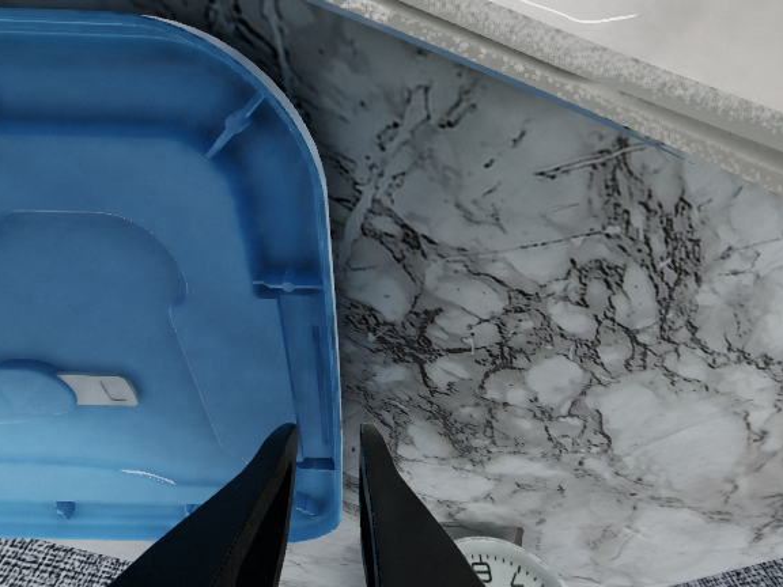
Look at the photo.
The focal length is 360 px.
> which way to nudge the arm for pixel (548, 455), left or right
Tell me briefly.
In this image, pixel (548, 455) sits on the gripper's right.
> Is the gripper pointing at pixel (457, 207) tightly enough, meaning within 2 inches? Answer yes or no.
No
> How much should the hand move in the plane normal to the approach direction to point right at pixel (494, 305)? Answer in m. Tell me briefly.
Shift 0.059 meters to the right and 0.045 meters up.
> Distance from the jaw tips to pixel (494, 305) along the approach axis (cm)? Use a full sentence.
The forward distance from the fingertips along the gripper's axis to pixel (494, 305) is 1.7 centimeters.
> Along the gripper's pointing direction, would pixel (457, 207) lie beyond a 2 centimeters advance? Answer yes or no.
No
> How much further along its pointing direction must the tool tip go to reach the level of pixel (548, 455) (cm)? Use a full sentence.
The approach-axis offset between the TCP and pixel (548, 455) is 3.7 centimeters.
